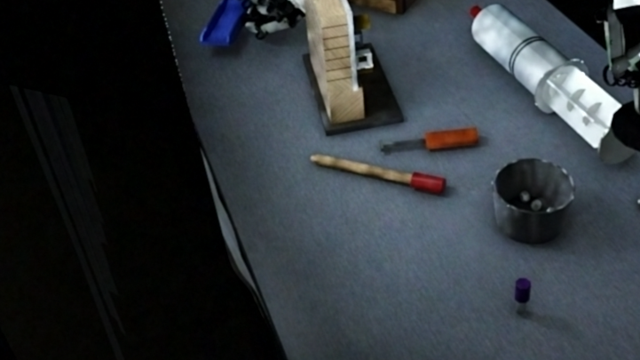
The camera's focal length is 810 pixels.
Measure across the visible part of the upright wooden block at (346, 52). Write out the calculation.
Physical size ≈ 11.2 cm
Opposite edges: (304, 66), (372, 45)
Apparent size = √((372 - 304)² + (66 - 45)²) = 71 px
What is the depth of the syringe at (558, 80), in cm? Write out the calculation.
Physical size ≈ 8.2 cm
Opposite edges: (536, 103), (580, 59)
Apparent size = √((580 - 536)² + (103 - 59)²) = 62 px
Distance from the camera = focal length · physical size / apparent size = 810 · 8.2 / 62 = 107.1 cm
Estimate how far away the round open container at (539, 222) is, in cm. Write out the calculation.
Physical size ≈ 10.2 cm
Opposite edges: (533, 158), (533, 244)
Apparent size = 244 - 158 = 86 px
Distance from the camera = focal length · physical size / apparent size = 810 · 10.2 / 86 = 96.1 cm
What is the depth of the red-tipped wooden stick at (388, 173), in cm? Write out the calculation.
Physical size ≈ 18.2 cm
Opposite edges: (310, 157), (445, 186)
Apparent size = √((445 - 310)² + (186 - 157)²) = 138 px
Distance from the camera = focal length · physical size / apparent size = 810 · 18.2 / 138 = 106.8 cm
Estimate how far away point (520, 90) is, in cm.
115.9
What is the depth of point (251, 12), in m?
1.23
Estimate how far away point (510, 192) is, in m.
0.97
